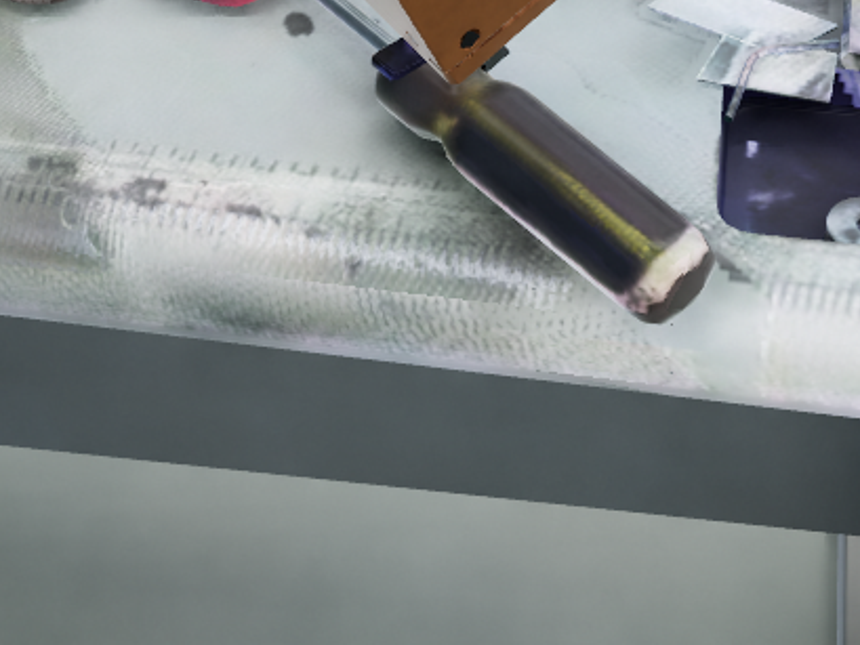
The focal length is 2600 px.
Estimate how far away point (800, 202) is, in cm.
72.3
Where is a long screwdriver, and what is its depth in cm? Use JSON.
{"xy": [568, 175], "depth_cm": 66.8}
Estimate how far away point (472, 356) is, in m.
0.700
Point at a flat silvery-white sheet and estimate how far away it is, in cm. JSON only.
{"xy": [713, 3], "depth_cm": 75.5}
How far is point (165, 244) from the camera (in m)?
0.696
